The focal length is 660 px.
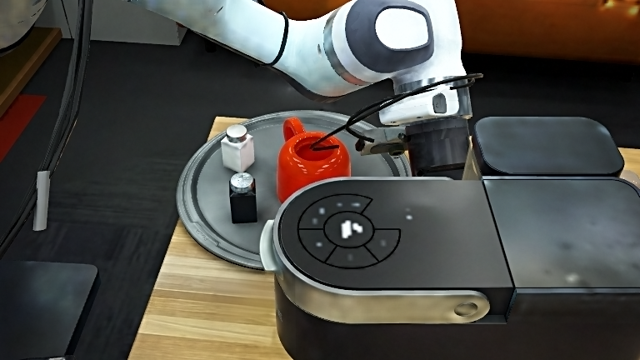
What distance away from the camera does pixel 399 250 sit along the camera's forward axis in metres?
0.477

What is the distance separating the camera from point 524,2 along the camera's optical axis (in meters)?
2.171

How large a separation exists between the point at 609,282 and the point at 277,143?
0.658 meters

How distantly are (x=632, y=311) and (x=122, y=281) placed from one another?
151.7 centimetres

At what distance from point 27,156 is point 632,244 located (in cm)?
203.9

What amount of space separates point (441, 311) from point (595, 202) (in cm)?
16.1

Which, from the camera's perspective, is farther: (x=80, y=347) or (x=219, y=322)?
(x=80, y=347)

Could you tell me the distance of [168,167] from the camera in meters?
2.119

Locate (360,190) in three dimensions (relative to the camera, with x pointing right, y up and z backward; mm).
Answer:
(32, -8, -523)

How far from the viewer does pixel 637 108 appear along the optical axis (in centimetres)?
240.6

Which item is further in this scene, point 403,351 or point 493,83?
point 493,83

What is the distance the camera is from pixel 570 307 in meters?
0.463

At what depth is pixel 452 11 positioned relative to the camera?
0.776 meters

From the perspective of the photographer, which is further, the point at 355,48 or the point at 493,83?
the point at 493,83

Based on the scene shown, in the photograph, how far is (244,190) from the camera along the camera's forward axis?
876 millimetres

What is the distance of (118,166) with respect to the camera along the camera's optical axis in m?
2.117

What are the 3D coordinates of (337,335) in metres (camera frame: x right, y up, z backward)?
(0.013, -0.113, -0.482)
